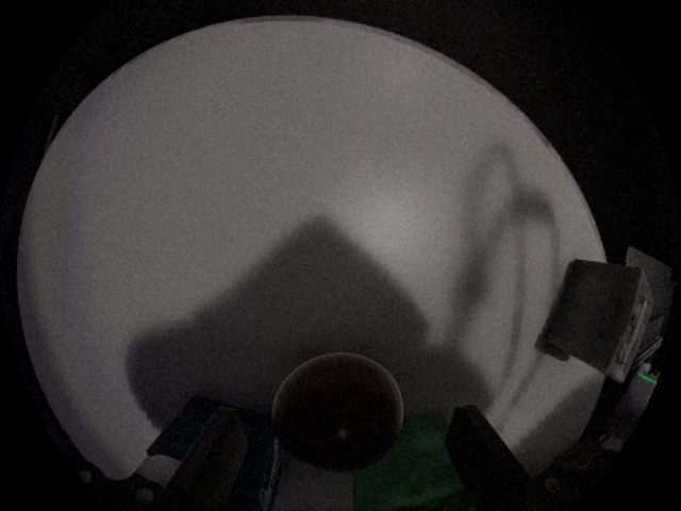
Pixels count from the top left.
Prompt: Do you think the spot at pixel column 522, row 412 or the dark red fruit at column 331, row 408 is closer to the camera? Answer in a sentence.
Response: Of the spot at pixel column 522, row 412 and the dark red fruit at column 331, row 408, the camera is closer to the dark red fruit at column 331, row 408.

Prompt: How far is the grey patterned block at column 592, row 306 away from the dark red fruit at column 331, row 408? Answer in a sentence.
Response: The grey patterned block at column 592, row 306 and the dark red fruit at column 331, row 408 are 14.2 centimeters apart.

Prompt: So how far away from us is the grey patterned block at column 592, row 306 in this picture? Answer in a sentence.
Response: The distance from the camera to the grey patterned block at column 592, row 306 is 7.3 centimeters.

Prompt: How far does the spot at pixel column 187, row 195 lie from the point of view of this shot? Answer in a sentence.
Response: From the viewpoint of this photo, the spot at pixel column 187, row 195 is 9.5 centimeters away.

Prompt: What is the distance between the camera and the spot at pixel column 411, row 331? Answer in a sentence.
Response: From where the picture was taken, the spot at pixel column 411, row 331 is about 10.0 centimeters away.

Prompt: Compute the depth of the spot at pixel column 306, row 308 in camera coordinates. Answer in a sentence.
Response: Relative to the camera, the spot at pixel column 306, row 308 sits at a depth of 9.9 centimeters.

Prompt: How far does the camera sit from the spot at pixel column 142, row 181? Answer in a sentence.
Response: Looking through the camera, the spot at pixel column 142, row 181 is about 9.4 centimeters away.

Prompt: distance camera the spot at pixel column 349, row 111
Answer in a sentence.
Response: From the lens, the spot at pixel column 349, row 111 is about 9.2 centimeters away.

